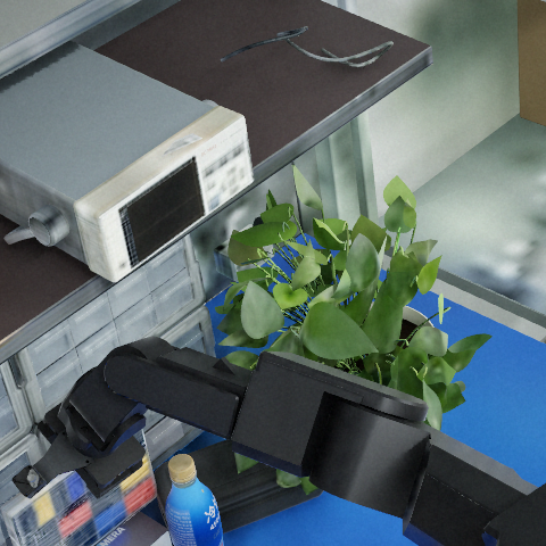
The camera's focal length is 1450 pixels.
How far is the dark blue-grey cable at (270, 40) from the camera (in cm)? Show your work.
Physical size ≈ 10.1 cm
Endpoints: (225, 56), (308, 27)
Apparent size = √((308 − 225)² + (56 − 27)²) = 88 px
Depth = focal length × physical size ÷ apparent size = 1450 × 10.1 ÷ 88 = 166.4 cm
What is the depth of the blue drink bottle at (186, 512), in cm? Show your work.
Physical size ≈ 5.8 cm
Endpoints: (166, 517), (217, 506)
Apparent size = √((217 − 166)² + (517 − 506)²) = 52 px
Depth = focal length × physical size ÷ apparent size = 1450 × 5.8 ÷ 52 = 161.7 cm
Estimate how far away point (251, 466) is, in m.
1.778
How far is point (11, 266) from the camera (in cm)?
150.6
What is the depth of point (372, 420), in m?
1.353
